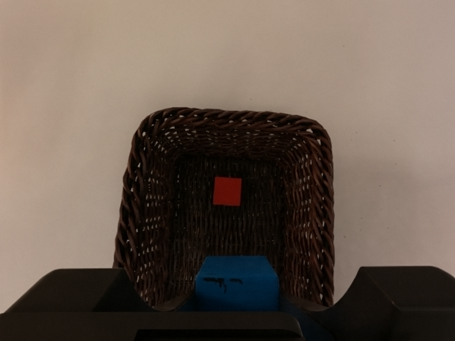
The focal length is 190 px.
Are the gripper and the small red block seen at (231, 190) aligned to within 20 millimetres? No.
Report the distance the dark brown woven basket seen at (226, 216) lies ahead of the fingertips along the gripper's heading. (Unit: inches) Still 3.6 inches.
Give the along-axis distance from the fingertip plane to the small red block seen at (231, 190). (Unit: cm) Approximately 8.1 centimetres.
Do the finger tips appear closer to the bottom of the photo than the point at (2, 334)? No.
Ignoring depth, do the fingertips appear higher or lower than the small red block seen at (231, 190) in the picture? In the picture, the fingertips appear lower than the small red block seen at (231, 190).
